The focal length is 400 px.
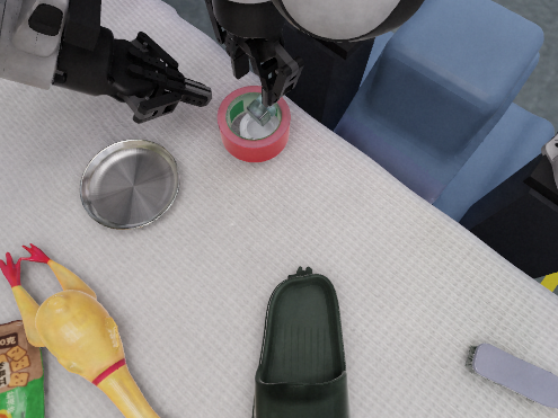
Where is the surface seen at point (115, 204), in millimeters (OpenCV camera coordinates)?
(-228, -7, 557)

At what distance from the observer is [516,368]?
465 millimetres

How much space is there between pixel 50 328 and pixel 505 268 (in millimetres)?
564

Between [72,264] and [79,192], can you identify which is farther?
[79,192]

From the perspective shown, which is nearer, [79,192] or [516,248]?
[79,192]

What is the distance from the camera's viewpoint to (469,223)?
2.606 feet

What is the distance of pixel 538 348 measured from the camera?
50.1cm

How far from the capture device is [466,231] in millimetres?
553

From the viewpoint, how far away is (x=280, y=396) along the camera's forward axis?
409mm

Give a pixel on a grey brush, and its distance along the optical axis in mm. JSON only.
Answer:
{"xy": [528, 376], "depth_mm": 463}

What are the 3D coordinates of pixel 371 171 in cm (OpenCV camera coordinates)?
(13.5, -5.5, 58.2)

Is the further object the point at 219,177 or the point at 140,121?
the point at 219,177

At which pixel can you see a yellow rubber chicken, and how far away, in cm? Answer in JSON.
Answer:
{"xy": [96, 337], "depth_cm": 44.8}

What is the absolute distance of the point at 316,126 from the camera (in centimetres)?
60.6

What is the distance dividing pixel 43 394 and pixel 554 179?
2.355 feet

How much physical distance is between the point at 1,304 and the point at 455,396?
1.888 ft

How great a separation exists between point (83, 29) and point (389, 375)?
0.495 meters

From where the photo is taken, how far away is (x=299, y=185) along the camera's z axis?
0.574 meters

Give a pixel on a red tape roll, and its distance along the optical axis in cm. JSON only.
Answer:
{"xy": [226, 119], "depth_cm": 55.8}

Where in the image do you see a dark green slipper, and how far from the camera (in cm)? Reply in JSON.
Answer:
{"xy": [290, 373], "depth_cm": 47.2}

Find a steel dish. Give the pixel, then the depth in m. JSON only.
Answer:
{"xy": [136, 180], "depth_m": 0.570}

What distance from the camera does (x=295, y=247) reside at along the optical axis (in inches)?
21.37
